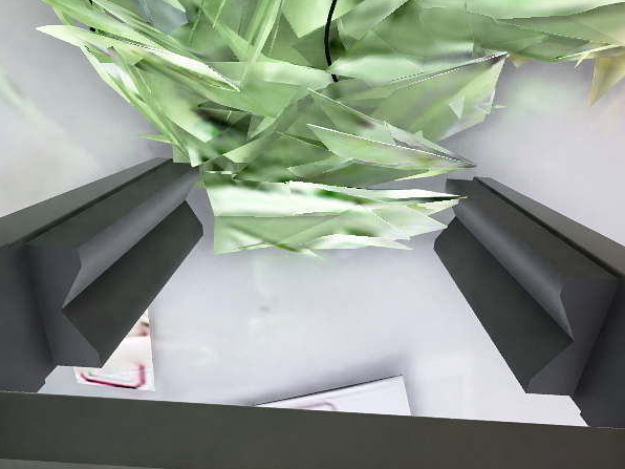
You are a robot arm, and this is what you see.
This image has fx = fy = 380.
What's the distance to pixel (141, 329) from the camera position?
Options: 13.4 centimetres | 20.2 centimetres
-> 13.4 centimetres
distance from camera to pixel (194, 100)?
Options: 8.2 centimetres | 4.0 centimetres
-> 8.2 centimetres
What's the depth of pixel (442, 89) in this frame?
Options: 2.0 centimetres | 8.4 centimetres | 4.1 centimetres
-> 8.4 centimetres
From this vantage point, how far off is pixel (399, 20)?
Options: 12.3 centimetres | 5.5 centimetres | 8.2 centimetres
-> 8.2 centimetres
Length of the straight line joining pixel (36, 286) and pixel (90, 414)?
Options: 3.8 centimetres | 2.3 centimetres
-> 3.8 centimetres
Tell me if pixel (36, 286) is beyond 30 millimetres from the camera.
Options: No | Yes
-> Yes
